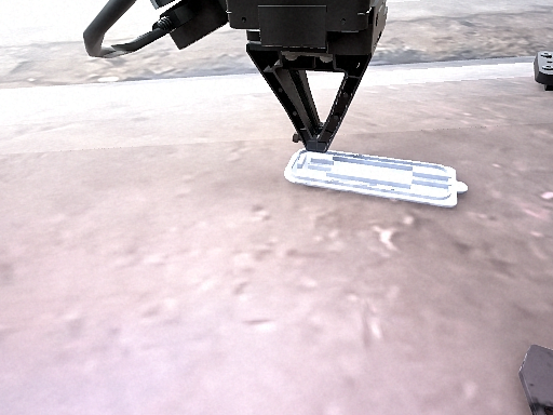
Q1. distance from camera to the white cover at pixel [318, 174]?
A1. Estimated at 26.4 centimeters.

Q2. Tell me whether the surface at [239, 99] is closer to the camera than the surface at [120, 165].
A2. no

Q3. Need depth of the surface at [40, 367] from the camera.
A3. Around 16.5 centimeters.

